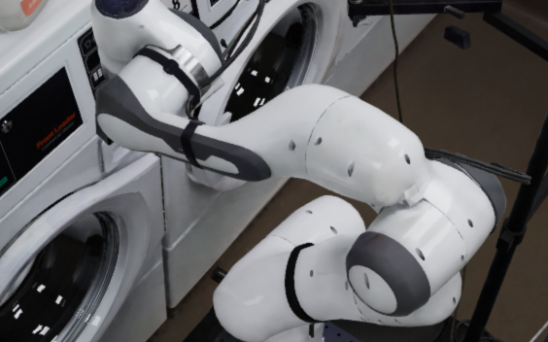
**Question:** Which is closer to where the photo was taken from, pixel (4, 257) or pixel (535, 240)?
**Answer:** pixel (4, 257)

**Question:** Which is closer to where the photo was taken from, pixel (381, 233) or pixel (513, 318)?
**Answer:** pixel (381, 233)

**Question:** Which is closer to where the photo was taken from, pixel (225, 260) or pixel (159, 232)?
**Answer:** pixel (159, 232)

